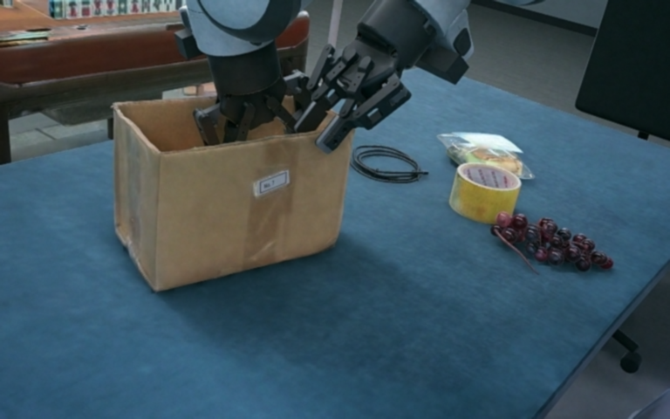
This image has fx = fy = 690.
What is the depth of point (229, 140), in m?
0.797
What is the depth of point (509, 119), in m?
1.394
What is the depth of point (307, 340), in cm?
67.8
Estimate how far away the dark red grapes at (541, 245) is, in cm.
85.7
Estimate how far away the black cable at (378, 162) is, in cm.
106.6
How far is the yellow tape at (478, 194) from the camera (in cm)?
94.1
